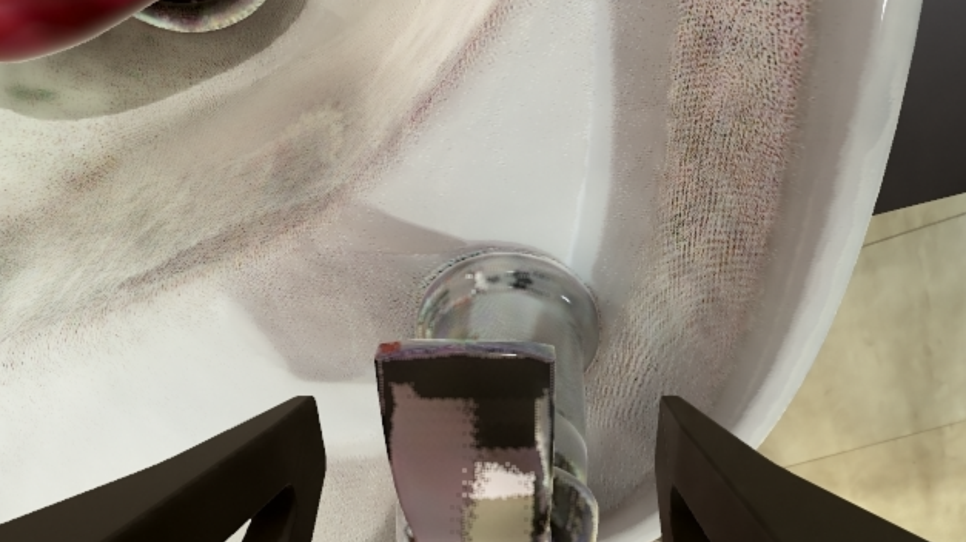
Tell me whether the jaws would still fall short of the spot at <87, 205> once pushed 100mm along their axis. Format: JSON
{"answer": true}
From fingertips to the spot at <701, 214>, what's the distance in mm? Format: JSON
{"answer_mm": 84}
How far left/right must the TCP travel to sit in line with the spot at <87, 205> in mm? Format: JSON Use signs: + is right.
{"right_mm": -182}
